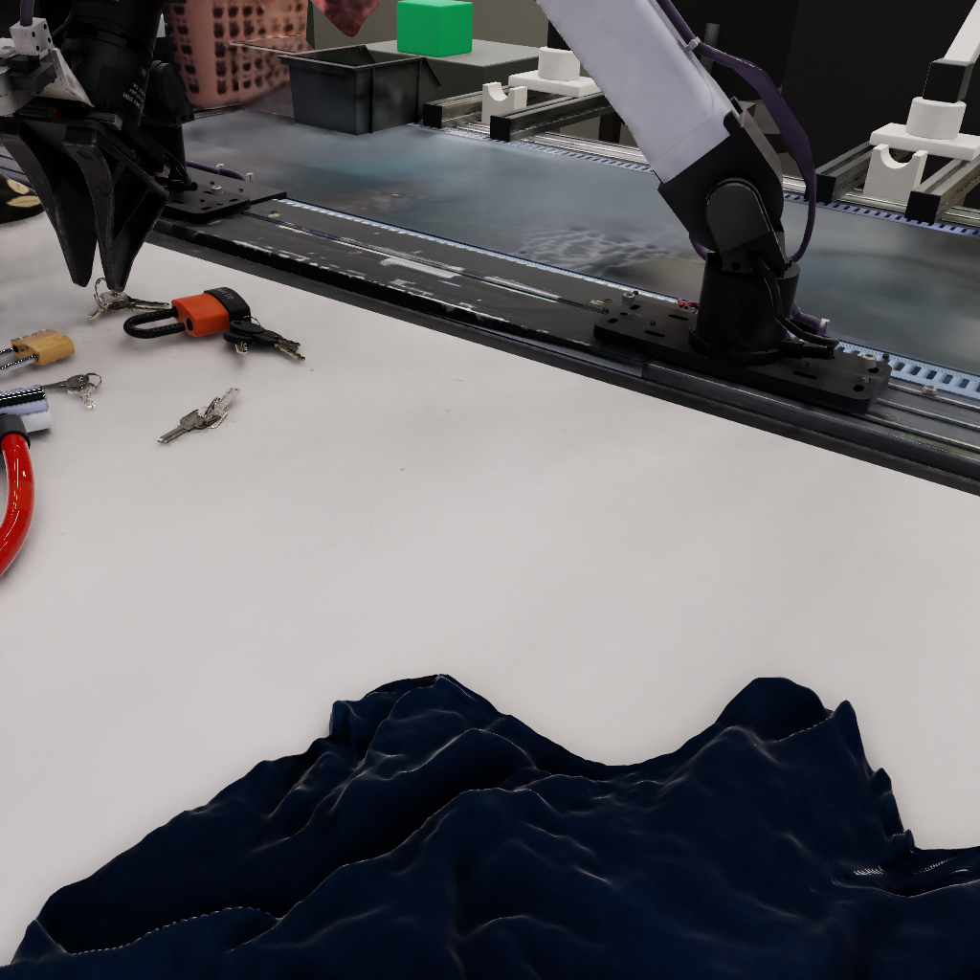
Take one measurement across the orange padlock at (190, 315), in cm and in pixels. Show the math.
True size ≈ 8.5 cm
Edges: (124, 330), (246, 303)
Size in the image = √((246 - 124)² + (330 - 303)²) = 125 px
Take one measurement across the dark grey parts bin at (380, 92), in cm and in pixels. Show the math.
True size ≈ 20.3 cm
Edges: (292, 98), (439, 80)
Size in the image = √((439 - 292)² + (98 - 80)²) = 148 px
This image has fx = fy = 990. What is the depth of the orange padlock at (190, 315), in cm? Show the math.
Distance = focal length · true size / size in the image = 990 · 8.5 / 125 = 67.3 cm
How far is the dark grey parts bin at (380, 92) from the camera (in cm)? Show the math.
Distance = focal length · true size / size in the image = 990 · 20.3 / 148 = 135.8 cm
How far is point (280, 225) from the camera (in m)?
0.93
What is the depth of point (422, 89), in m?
1.33
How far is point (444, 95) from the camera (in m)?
2.00
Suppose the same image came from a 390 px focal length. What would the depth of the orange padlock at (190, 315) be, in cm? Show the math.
Distance = focal length · true size / size in the image = 390 · 8.5 / 125 = 26.5 cm
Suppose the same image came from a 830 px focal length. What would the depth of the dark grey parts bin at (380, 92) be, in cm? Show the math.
Distance = focal length · true size / size in the image = 830 · 20.3 / 148 = 113.8 cm
